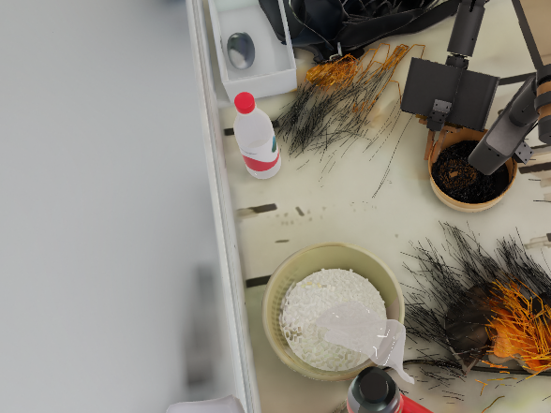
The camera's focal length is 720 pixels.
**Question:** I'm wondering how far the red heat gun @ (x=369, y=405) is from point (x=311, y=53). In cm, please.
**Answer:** 72.2

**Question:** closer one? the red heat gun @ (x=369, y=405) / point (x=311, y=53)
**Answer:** red heat gun @ (x=369, y=405)

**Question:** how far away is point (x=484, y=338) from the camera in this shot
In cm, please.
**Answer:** 107.4

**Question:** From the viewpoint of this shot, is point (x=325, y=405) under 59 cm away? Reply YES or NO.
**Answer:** NO

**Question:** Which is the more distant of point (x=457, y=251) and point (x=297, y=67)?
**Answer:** point (x=297, y=67)

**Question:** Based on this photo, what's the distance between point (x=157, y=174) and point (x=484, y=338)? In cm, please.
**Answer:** 54.5

